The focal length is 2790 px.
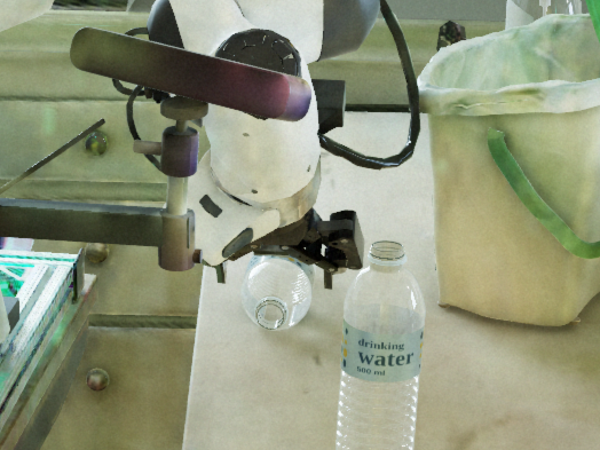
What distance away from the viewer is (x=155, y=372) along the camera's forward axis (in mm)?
3457

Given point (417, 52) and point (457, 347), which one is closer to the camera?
point (457, 347)

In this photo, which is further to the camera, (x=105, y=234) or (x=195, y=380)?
(x=195, y=380)

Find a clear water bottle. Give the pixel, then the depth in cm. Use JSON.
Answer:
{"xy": [386, 308], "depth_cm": 204.2}

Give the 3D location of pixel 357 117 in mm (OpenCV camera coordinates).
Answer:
(61, -114, 2949)

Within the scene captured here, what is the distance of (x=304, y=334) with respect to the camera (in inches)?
94.11

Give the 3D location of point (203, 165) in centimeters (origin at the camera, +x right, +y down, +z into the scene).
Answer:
(-7.7, -4.7, 221.9)

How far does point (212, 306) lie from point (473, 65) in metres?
0.32

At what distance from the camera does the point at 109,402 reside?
347.1 centimetres

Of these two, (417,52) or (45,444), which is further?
(45,444)

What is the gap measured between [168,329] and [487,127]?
115.9 cm

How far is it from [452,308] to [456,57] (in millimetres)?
221

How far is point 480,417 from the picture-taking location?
2.24 meters

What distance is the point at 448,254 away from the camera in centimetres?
242.3

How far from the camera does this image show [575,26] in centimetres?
254.8

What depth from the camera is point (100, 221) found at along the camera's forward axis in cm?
187.3

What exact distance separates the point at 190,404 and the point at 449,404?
0.687 ft

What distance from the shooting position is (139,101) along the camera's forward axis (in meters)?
3.34
